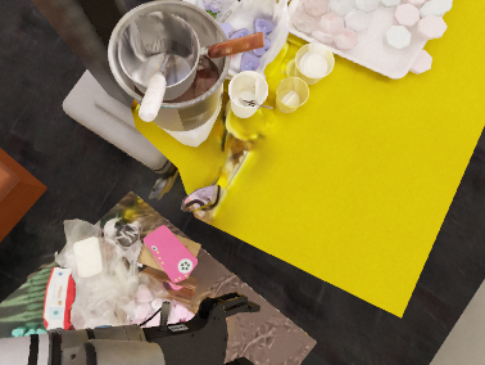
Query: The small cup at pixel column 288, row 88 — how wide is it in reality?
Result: around 56 mm
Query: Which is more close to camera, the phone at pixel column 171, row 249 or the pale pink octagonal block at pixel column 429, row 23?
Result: the pale pink octagonal block
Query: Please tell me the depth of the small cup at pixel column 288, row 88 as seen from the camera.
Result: around 453 mm
